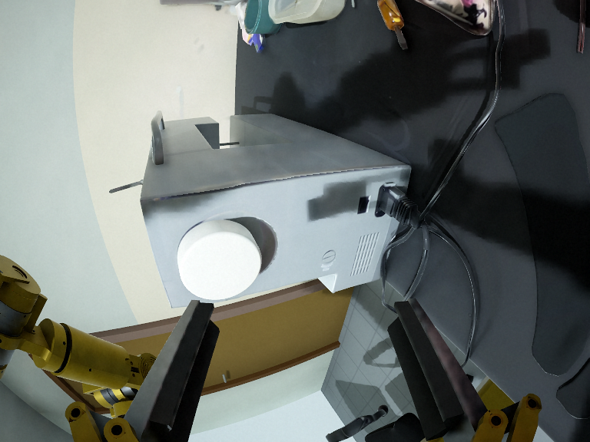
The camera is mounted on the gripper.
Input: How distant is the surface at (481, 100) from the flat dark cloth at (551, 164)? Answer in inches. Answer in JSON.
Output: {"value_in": 3.5}
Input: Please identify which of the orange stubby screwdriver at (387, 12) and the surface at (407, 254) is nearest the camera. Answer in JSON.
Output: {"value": "orange stubby screwdriver at (387, 12)"}
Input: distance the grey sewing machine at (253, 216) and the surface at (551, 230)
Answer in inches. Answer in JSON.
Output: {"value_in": 10.2}
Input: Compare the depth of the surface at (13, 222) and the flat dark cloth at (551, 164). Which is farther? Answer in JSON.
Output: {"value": "surface at (13, 222)"}
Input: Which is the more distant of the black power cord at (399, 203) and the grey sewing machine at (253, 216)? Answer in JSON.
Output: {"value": "black power cord"}
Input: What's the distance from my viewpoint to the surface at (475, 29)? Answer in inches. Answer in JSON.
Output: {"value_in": 5.8}
